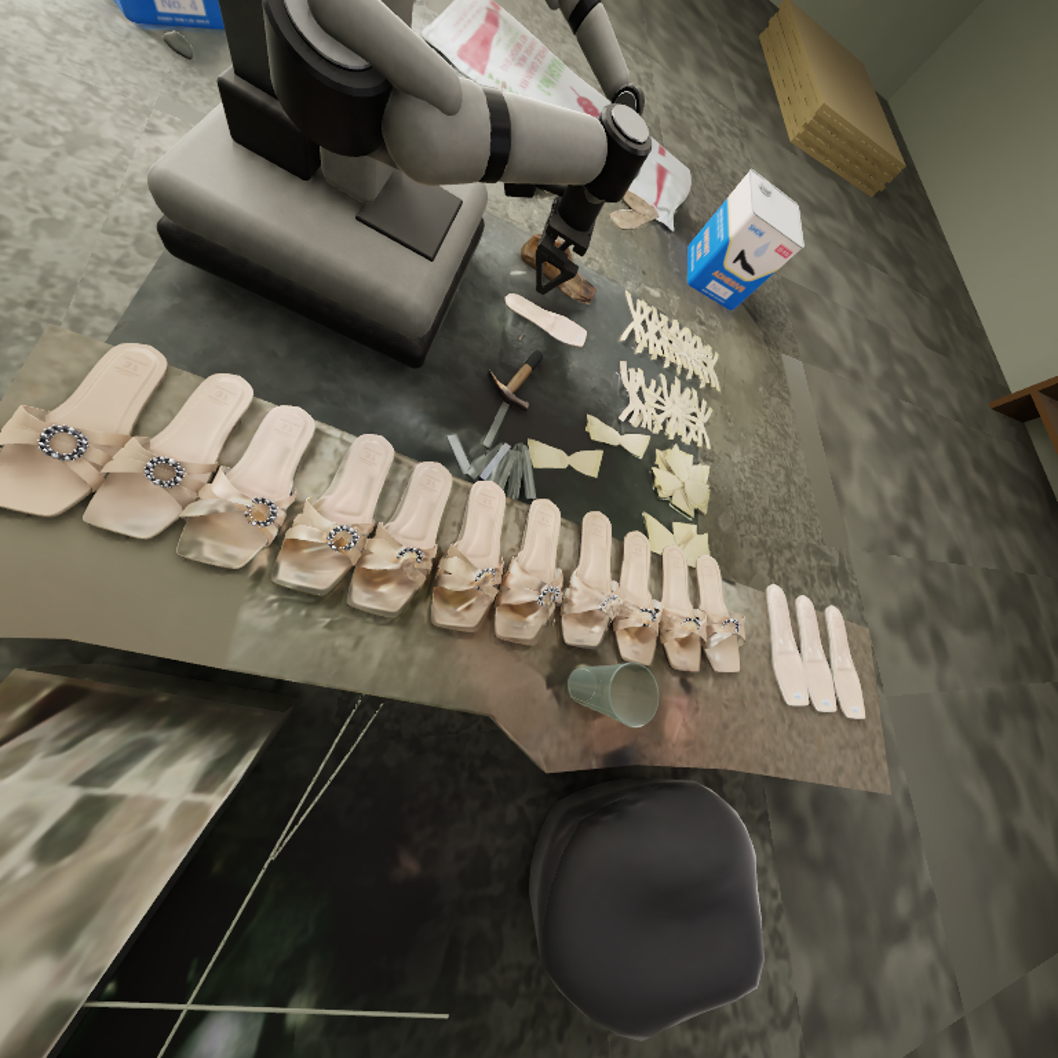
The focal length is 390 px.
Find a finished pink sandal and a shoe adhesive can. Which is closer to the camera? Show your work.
Finished pink sandal: at (396, 572), depth ≈ 56.5 cm
Shoe adhesive can: at (761, 234), depth ≈ 122.4 cm
Comparison: 56.5 < 122.4
Closer to the camera: finished pink sandal
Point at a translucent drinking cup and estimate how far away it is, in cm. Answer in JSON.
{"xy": [630, 681], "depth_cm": 57.4}
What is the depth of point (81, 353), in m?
0.500
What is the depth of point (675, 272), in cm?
140.1
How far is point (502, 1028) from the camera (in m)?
0.629
